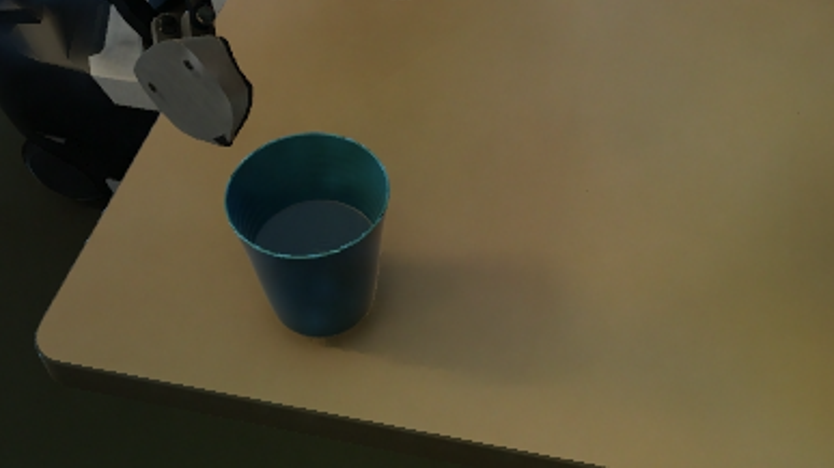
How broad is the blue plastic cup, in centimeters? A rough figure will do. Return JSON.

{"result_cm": 7}

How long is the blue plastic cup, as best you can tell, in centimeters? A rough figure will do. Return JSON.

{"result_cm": 10}

